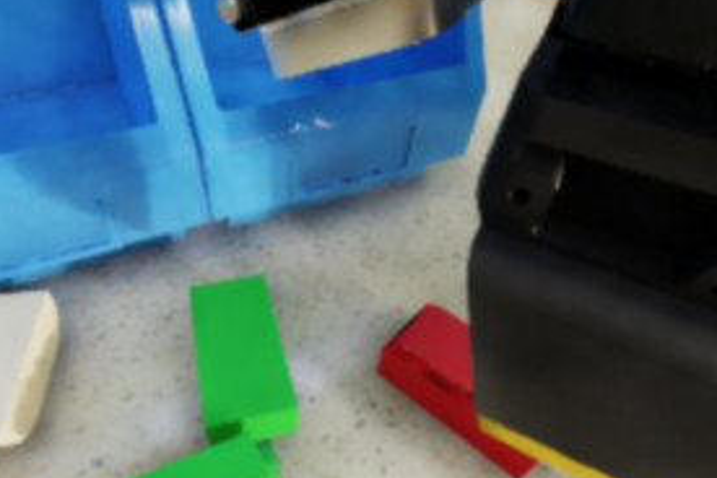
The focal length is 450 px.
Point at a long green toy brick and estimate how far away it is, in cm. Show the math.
Location: (255, 406)
Edge pixels: (197, 368), (285, 353)
Size in the image = √((285 − 197)² + (368 − 353)²) = 89 px
Real size ≈ 3.2 cm
Depth = focal length × real size ÷ size in the image = 450 × 3.2 ÷ 89 = 16.2 cm
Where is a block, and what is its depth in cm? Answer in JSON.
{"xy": [1, 370], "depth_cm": 15.9}
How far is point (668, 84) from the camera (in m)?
0.06
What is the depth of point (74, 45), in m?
0.33
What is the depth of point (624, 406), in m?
0.06
